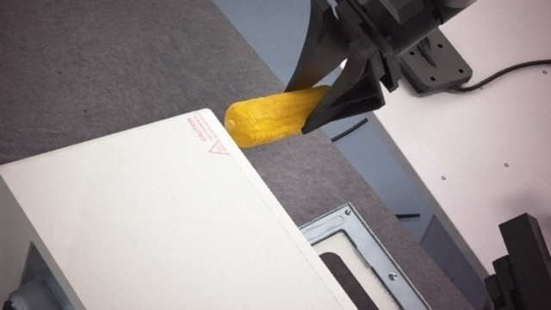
Which is closer to the camera if you compare the spot at pixel 488,251 and the spot at pixel 46,288? The spot at pixel 46,288
The spot at pixel 267,43: how much farther than the spot at pixel 117,90 in metres? 1.27 m
How far does the camera sit from the spot at pixel 340,101 in metres? 1.52 m
Any idea how far the spot at pixel 488,251 is from the spot at pixel 46,288 in metres? 0.55 m
please estimate depth for the spot at pixel 113,10
I need it in metres. 1.75 m
From this vantage point, how far off is the spot at pixel 94,257 in metres? 1.25 m
